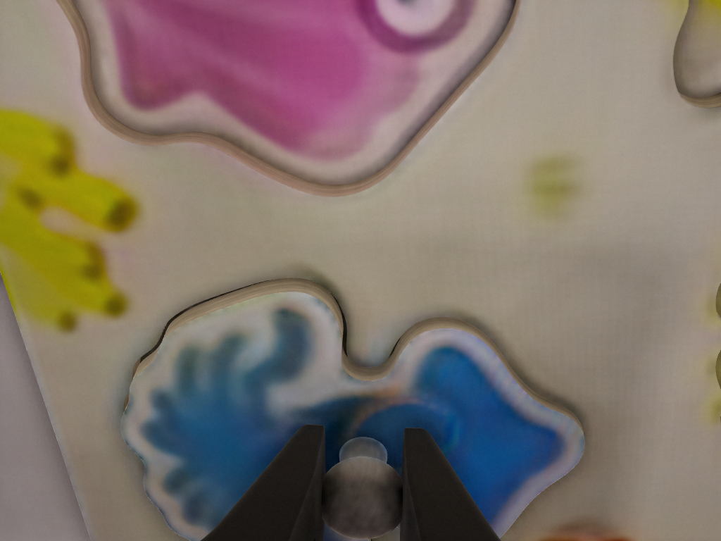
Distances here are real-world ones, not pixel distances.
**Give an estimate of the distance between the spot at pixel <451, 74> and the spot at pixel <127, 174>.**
41 mm

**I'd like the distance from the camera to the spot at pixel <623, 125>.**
96 mm

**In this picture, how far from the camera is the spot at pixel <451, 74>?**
98 mm

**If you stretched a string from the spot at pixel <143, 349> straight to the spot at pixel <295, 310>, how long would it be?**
24 mm

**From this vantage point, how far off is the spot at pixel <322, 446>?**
107 mm

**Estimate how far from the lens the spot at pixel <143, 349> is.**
115 mm

